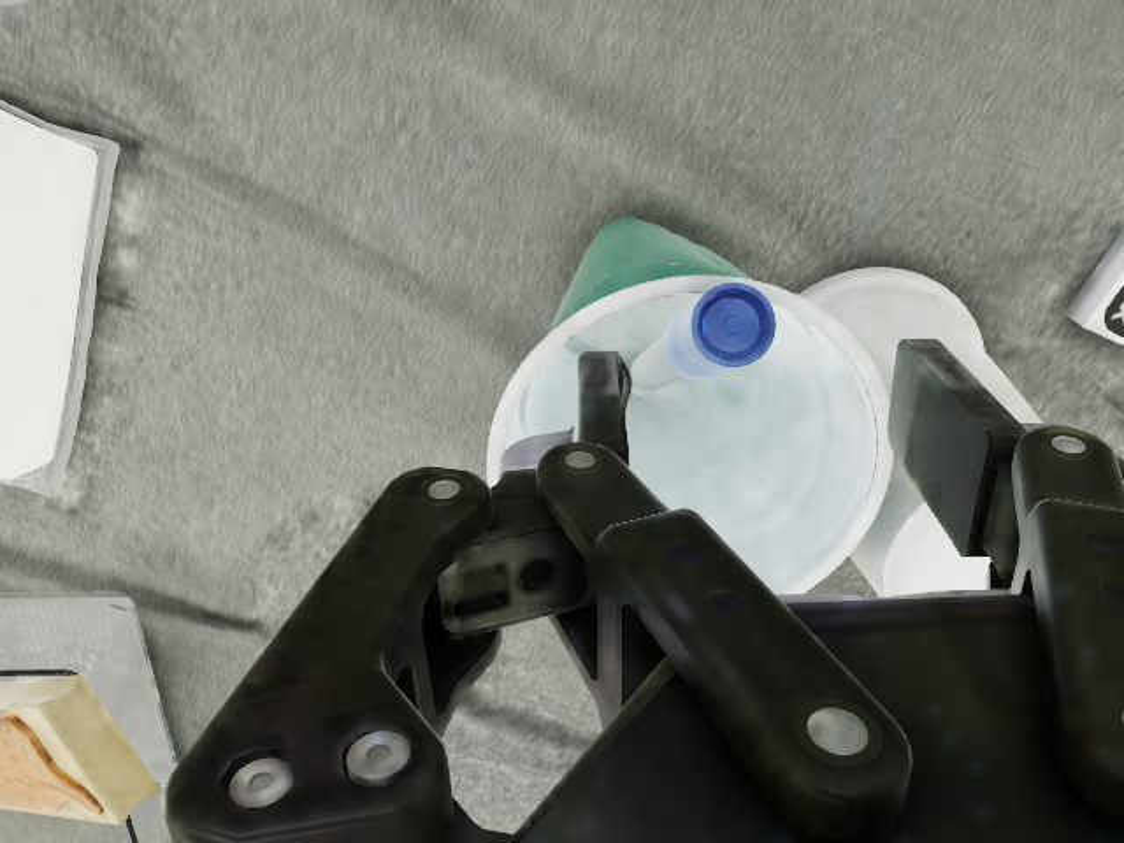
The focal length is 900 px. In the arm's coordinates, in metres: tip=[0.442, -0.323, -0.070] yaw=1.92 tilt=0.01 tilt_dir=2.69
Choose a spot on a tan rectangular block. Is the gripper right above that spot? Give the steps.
Tan rectangular block: pixel (65, 764)
Where the gripper would land: (744, 364)
Error right in the picture ≈ -0.215 m
Error up in the picture ≈ -0.171 m
Picture right, in the arm's axes = (cos(yaw), sin(yaw)) = (cos(1.92), sin(1.92)) = (-0.342, 0.940)
Picture up, in the arm's axes = (-sin(yaw), cos(yaw)) = (-0.940, -0.342)
Move = error right · picture right + error up · picture up = -0.215 · (-0.342, 0.940) + (-0.171) · (-0.940, -0.342) = (0.234, -0.144) m
New position = tip + move = (0.442, -0.323) + (0.234, -0.144) = (0.676, -0.467) m
Distance to move = √(0.234² + (-0.144)²) = 0.275 m
Lined up (within 0.02 m)? 0.275 ≥ 0.02, so no
